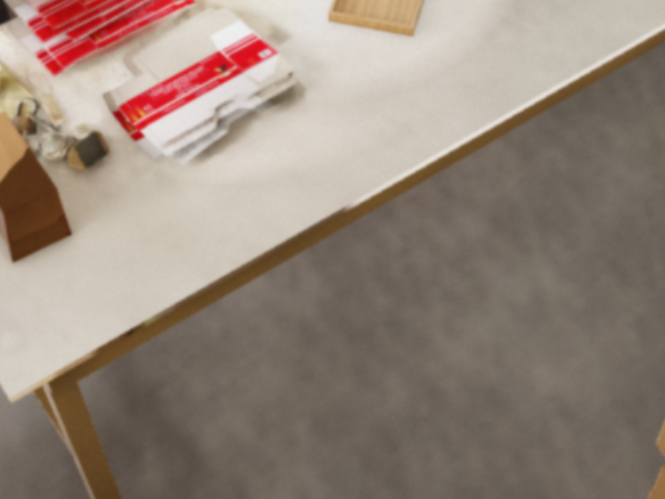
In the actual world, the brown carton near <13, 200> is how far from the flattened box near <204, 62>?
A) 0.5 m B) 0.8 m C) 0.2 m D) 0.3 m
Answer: A)
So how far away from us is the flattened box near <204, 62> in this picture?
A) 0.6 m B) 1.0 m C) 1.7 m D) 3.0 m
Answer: D)
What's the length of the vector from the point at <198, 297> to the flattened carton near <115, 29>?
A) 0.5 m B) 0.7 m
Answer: B)
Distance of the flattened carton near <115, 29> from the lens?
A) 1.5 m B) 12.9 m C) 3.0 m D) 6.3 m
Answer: C)
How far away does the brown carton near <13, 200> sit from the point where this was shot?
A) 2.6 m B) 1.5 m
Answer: A)
